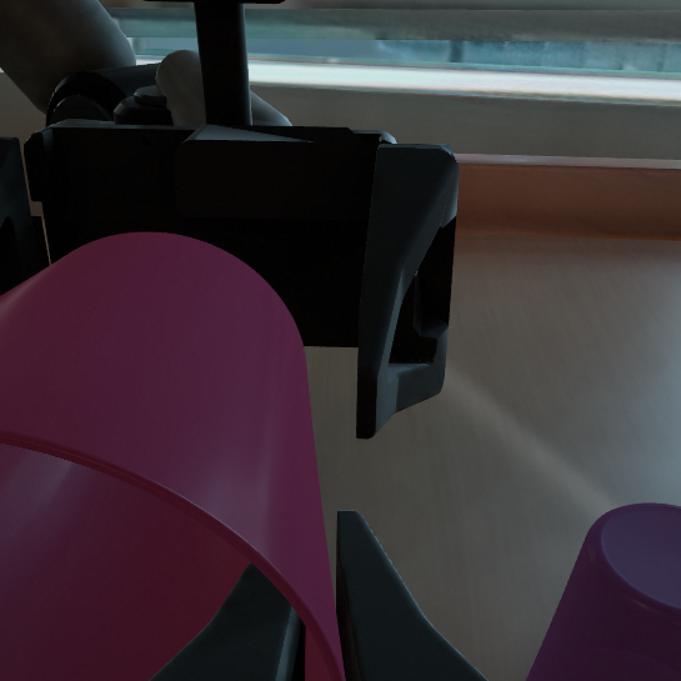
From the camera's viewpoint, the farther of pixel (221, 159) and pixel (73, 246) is pixel (73, 246).
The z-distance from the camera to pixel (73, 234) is 23.8 centimeters.
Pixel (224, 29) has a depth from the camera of 22.4 centimeters.
